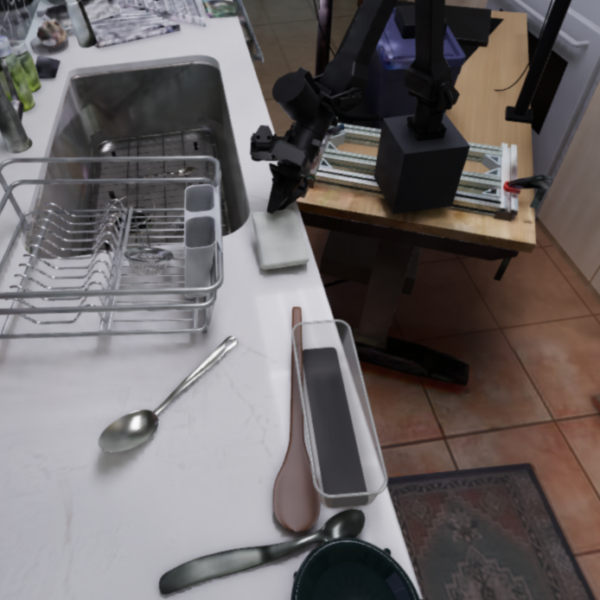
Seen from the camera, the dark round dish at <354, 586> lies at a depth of 57 cm.
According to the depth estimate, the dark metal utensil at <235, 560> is 59 cm from the camera.
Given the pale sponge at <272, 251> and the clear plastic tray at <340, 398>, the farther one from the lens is the pale sponge.
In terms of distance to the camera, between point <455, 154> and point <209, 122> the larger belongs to point <209, 122>.
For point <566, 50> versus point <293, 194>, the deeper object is point <566, 50>.
